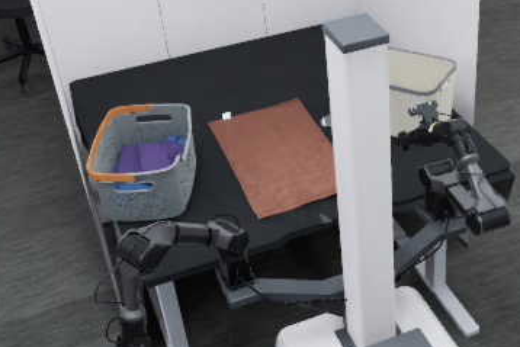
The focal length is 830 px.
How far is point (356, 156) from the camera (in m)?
1.852
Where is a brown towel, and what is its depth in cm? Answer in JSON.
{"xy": [297, 173], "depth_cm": 263.5}
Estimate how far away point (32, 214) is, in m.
3.707
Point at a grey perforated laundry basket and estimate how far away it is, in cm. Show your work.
Position in the image: (98, 166)
Edges: (87, 162), (196, 162)
Size in pixels = 196 − 87 = 109 px
True size ≈ 34.1 cm
Depth = focal length × true size / size in pixels = 830 × 34.1 / 109 = 259.7 cm
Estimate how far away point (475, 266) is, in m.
3.351
